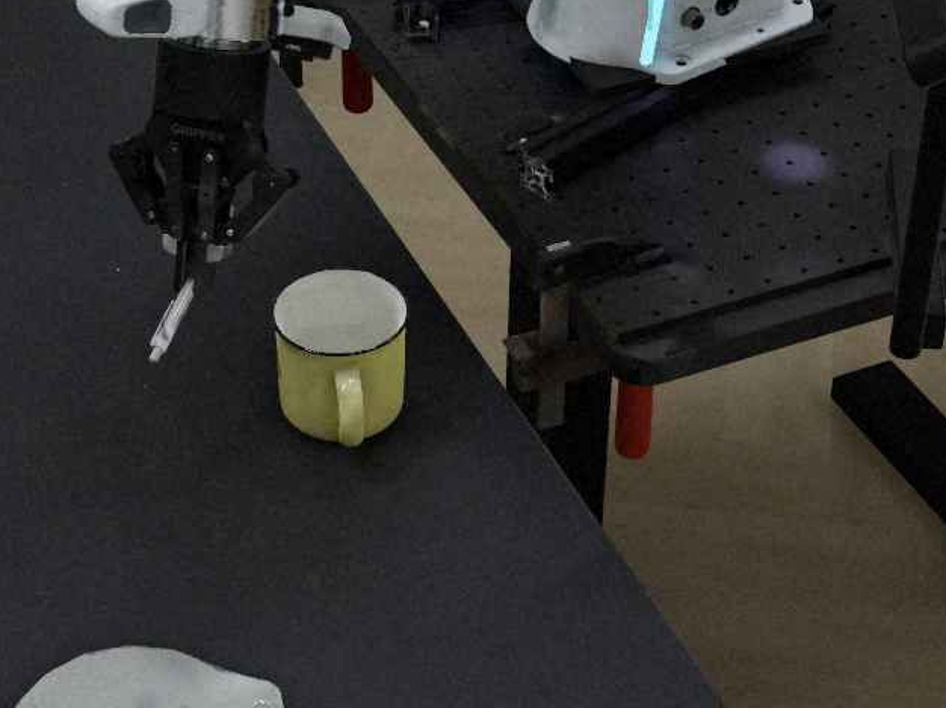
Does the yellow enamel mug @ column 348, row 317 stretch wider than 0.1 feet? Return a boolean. true
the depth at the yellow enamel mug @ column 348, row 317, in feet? 6.0 feet
